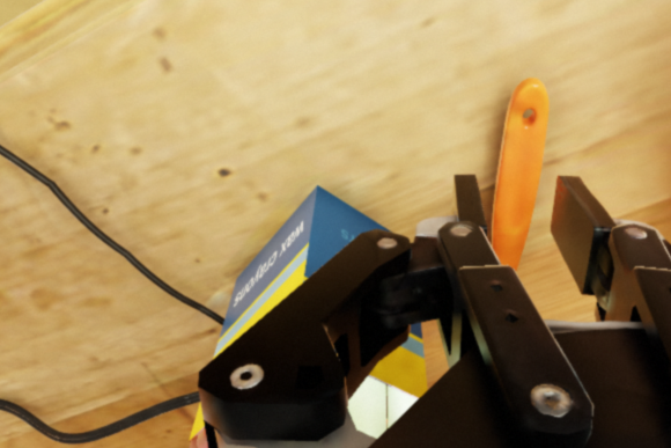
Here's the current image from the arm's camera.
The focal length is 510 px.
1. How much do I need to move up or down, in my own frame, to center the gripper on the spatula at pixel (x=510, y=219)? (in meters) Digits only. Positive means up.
-0.030
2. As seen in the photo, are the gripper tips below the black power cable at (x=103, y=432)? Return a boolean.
false
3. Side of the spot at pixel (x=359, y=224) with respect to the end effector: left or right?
left
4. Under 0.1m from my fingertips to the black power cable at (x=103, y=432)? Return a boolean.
false
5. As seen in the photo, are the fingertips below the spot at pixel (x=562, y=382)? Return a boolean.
false
